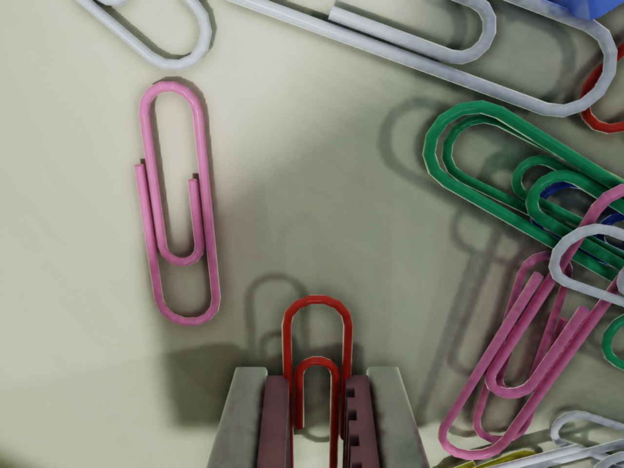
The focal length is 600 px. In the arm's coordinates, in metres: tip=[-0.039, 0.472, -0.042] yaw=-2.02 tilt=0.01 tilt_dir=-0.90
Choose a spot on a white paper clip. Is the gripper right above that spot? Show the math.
White paper clip: pixel (325, 28)
Going straight down, the gripper lands at: (316, 391)
Offset right in the picture ≈ 0.001 m
Offset up in the picture ≈ 0.054 m
Picture right, in the arm's axes = (cos(yaw), sin(yaw)) = (cos(-2.02), sin(-2.02)) = (-0.434, -0.901)
Picture up, in the arm's axes = (-sin(yaw), cos(yaw)) = (0.901, -0.434)
Move = offset right · picture right + offset up · picture up = 0.001 · (-0.434, -0.901) + 0.054 · (0.901, -0.434) = (0.048, -0.024) m
Goal = tip + move = (-0.039, 0.472) + (0.048, -0.024) = (0.009, 0.448) m
Distance to move = √(0.048² + (-0.024)²) = 0.054 m
Lined up (within 0.02 m)? 0.054 ≥ 0.02, so no
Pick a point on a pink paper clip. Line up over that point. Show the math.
Pink paper clip: pixel (192, 102)
Going straight down, the gripper lands at: (316, 391)
Offset right in the picture ≈ -0.014 m
Offset up in the picture ≈ 0.045 m
Picture right, in the arm's axes = (cos(yaw), sin(yaw)) = (cos(-2.02), sin(-2.02)) = (-0.434, -0.901)
Picture up, in the arm's axes = (-sin(yaw), cos(yaw)) = (0.901, -0.434)
Move = offset right · picture right + offset up · picture up = -0.014 · (-0.434, -0.901) + 0.045 · (0.901, -0.434) = (0.047, -0.007) m
Goal = tip + move = (-0.039, 0.472) + (0.047, -0.007) = (0.008, 0.465) m
Distance to move = √(0.047² + (-0.007)²) = 0.048 m
Lined up to begin with (within 0.02 m)? 0.048 ≥ 0.02, so no
